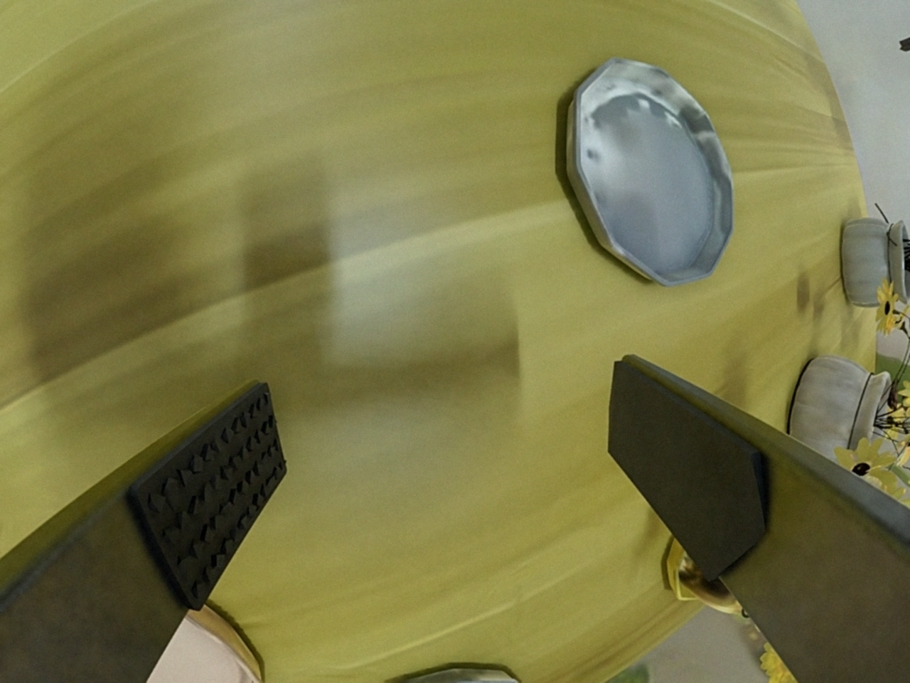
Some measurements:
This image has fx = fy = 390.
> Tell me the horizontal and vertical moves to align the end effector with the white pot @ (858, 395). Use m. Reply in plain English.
0.300 m right and 0.039 m down should do it.
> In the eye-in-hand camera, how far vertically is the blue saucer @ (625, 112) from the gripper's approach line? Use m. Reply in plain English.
Move 0.111 m up.
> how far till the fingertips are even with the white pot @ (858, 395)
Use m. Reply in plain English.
0.071 m along the approach axis.
